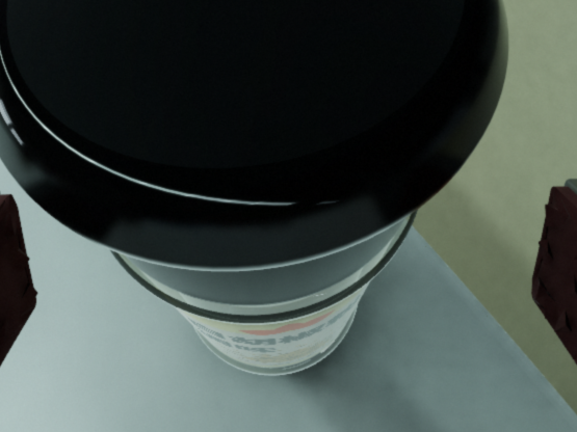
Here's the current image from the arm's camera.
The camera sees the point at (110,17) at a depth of 0.036 m.
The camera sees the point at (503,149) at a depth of 0.995 m.
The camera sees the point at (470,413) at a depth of 0.131 m.
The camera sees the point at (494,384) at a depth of 0.133 m.
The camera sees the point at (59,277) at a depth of 0.142 m.
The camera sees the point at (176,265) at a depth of 0.035 m.
